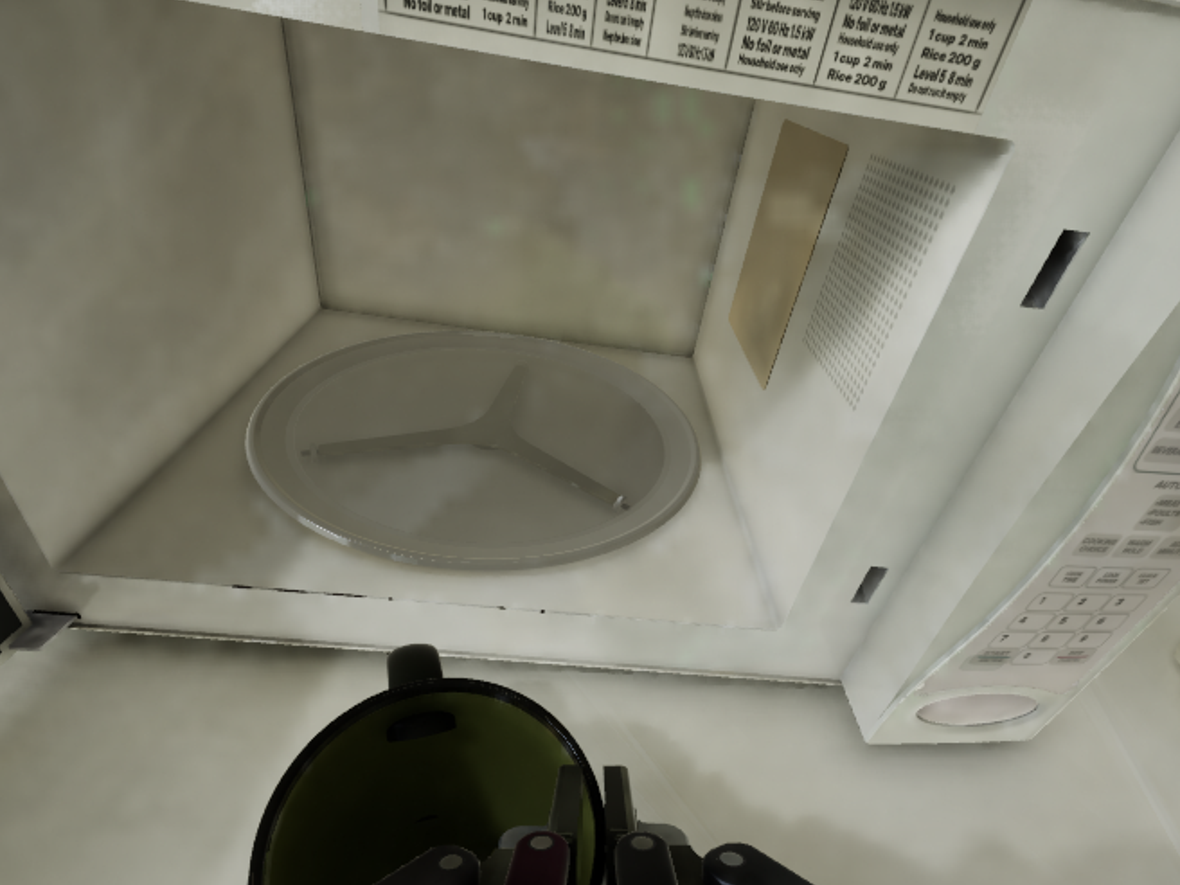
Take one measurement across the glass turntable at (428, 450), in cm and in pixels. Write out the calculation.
Physical size ≈ 29.0 cm
Endpoints: (246, 450), (701, 450)
Size in pixels = 701 - 246 = 455 px
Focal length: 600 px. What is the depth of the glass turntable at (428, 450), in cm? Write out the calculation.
Distance = focal length × physical size / size in pixels = 600 × 29.0 / 455 = 38.2 cm
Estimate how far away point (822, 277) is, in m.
0.298
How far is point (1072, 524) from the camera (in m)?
0.218
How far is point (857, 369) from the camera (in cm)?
25.6
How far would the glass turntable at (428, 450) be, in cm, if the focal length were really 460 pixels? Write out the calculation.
Distance = focal length × physical size / size in pixels = 460 × 29.0 / 455 = 29.3 cm
